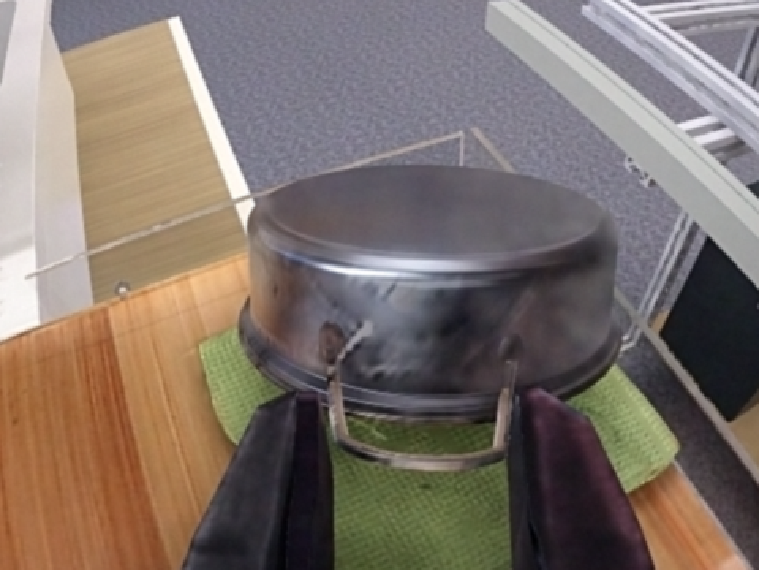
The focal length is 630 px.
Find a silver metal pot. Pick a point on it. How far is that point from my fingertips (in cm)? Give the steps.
Where the fingertips would meet: pixel (420, 430), depth ~ 11.2 cm
Silver metal pot: pixel (513, 268), depth ~ 11.3 cm
Forward = object depth - fingertip depth = 11.3 - 11.2 = 0.1 cm
Right of the fingertips ~ 1.7 cm
Down from the fingertips ~ -2.9 cm
Total distance = sqrt(forward**2 + right**2 + down**2) = sqrt(0.1**2 + 1.7**2 + (-2.9)**2) = 3.4 cm
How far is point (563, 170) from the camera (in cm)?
117.2
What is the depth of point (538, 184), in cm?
16.7
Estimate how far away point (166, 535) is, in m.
0.149
